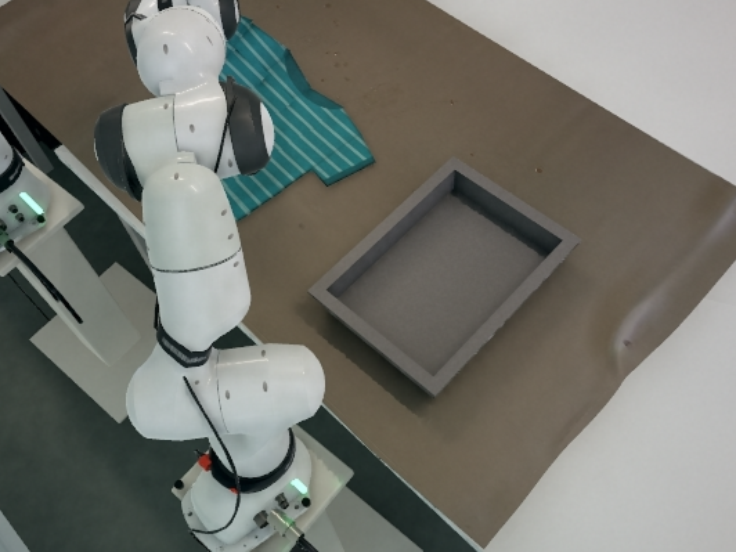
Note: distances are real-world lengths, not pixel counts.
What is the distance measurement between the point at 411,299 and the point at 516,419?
267mm

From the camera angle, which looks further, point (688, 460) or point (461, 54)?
point (461, 54)

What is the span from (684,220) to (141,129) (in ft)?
3.097

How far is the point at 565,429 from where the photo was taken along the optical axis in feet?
3.870

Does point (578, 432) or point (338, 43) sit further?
point (338, 43)

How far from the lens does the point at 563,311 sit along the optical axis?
1.284 m

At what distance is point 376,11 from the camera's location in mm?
1692

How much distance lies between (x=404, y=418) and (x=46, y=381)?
1.317 meters

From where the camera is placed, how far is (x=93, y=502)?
1.931 metres

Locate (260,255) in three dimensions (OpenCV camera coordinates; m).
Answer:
(-0.194, -0.037, 1.381)

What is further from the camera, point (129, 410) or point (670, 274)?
point (670, 274)

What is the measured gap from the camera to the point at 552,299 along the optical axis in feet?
4.255

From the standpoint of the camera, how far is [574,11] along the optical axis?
165.2cm

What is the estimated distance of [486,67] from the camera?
158.3 cm

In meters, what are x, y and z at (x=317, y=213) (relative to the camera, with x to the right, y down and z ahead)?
(-0.094, -0.115, 1.420)

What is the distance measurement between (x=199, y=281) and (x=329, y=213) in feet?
1.852

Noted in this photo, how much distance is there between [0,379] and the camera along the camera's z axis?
2.127m
